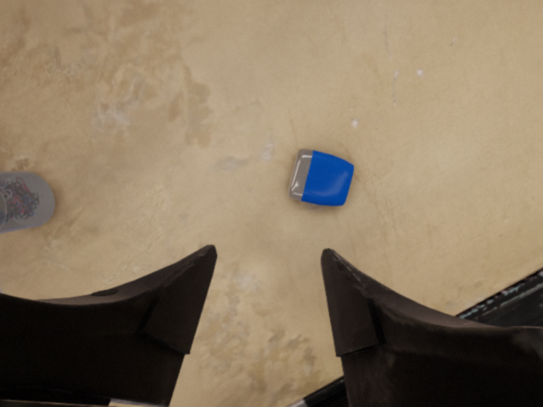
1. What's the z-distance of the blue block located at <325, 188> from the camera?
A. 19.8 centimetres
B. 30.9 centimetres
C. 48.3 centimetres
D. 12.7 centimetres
A
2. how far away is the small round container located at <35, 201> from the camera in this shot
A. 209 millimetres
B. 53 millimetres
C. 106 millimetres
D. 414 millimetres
A
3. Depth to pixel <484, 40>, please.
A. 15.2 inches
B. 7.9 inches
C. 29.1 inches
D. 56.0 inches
B
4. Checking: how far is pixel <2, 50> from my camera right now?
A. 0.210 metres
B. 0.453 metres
A
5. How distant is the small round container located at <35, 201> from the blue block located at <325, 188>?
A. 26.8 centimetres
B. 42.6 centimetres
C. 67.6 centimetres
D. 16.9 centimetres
A
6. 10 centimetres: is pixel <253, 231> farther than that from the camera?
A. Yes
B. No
A
